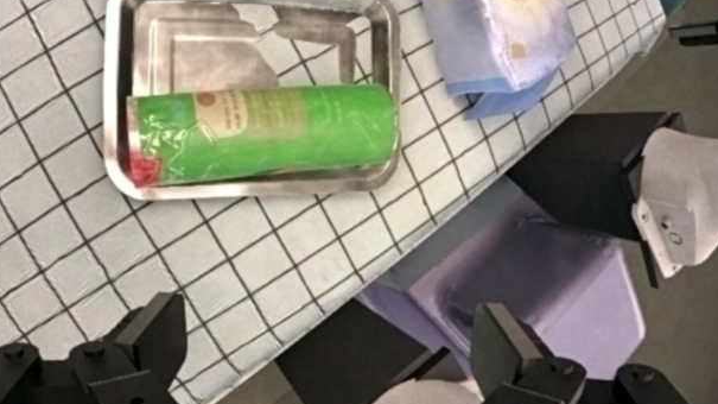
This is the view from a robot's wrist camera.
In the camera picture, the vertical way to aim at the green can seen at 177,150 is up.
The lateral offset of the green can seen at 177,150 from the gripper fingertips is 10.7 cm left.
